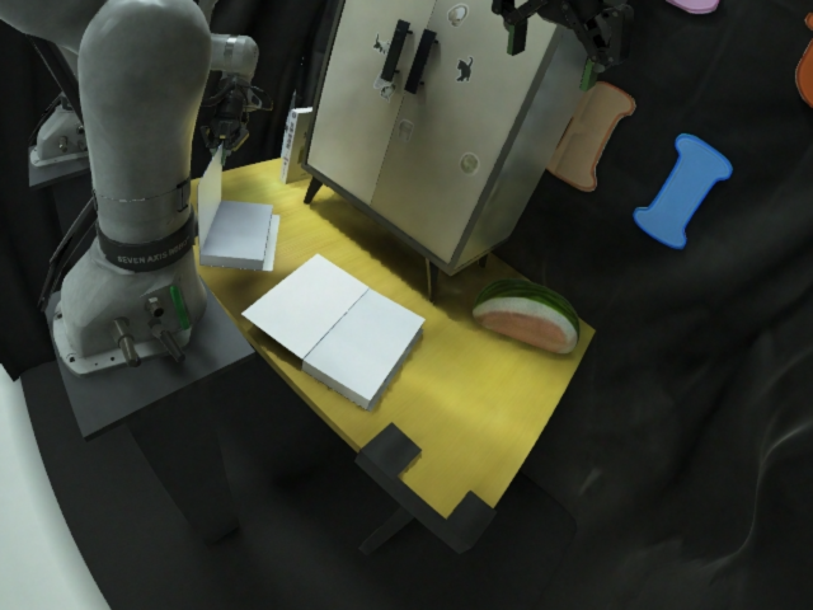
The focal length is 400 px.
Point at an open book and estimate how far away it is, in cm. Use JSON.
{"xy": [353, 359], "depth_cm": 75.2}
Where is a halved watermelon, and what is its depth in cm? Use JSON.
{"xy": [501, 299], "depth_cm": 92.5}
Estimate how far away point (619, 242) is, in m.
0.994
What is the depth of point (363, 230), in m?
1.133
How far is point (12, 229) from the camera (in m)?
0.806
